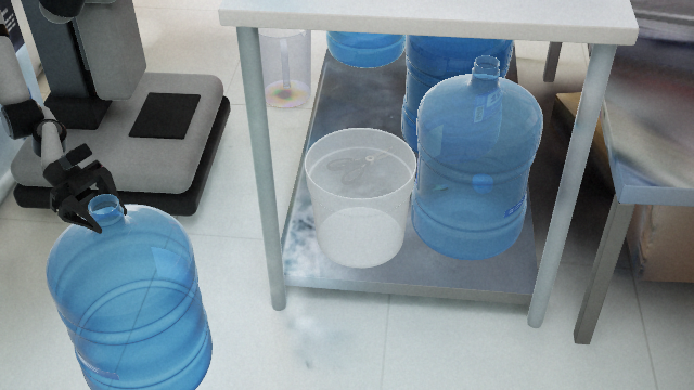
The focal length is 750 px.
<question>Checking: how far is the white plastic bucket near (364,181) from my camera right now (m)? Leave out the unit.</question>
<answer>1.87</answer>
<question>Say how much deeper the surface at (60,25) sits than the blue water jug near (113,295). Answer in m. Leave out the unit.</question>
<answer>0.55</answer>
<question>What's the z-distance of the surface at (99,33) from the camera (m)? Leave out the unit.</question>
<answer>1.80</answer>
